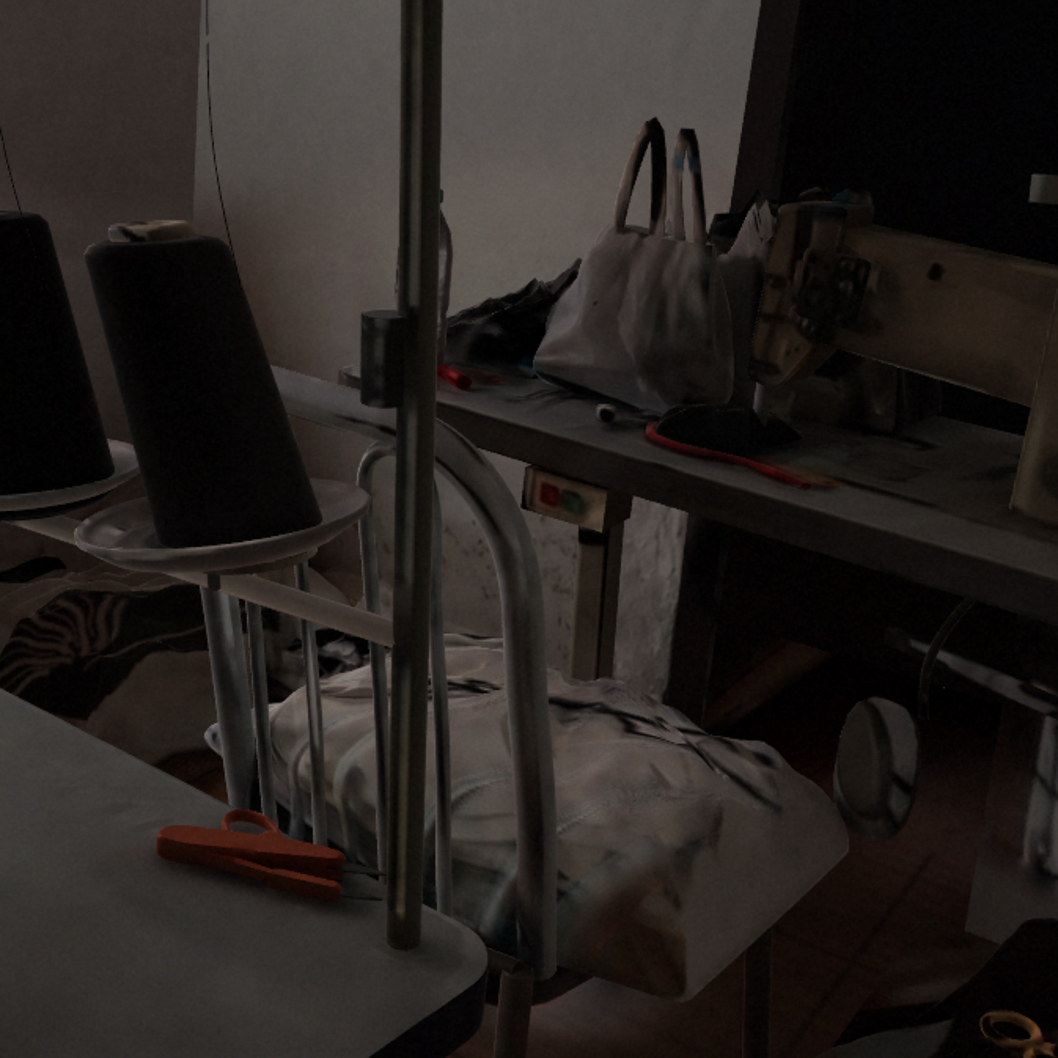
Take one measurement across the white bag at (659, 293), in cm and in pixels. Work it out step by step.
Real span ~ 27.8 cm
Endpoints: (623, 405), (701, 164)
Span in pixels = sqrt((701 - 623)**2 + (405 - 164)**2) = 253 px
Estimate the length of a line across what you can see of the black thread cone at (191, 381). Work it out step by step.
Real span ~ 6.5 cm
Endpoints: (121, 400), (268, 361)
Span in pixels = sqrt((268 - 121)**2 + (400 - 361)**2) = 152 px
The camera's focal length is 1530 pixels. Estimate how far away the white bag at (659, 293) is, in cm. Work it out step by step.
Distance from the camera = focal length * real span / span in pixels = 1530 * 27.8 / 253 = 168.1 cm
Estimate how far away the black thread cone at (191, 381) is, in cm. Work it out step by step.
Distance from the camera = focal length * real span / span in pixels = 1530 * 6.5 / 152 = 65.4 cm
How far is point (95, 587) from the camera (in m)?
2.650
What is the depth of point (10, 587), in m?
2.751
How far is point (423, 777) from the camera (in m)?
0.680
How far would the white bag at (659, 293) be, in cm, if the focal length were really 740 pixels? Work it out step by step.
Distance from the camera = focal length * real span / span in pixels = 740 * 27.8 / 253 = 81.3 cm
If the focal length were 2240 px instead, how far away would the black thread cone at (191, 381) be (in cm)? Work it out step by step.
Distance from the camera = focal length * real span / span in pixels = 2240 * 6.5 / 152 = 95.8 cm
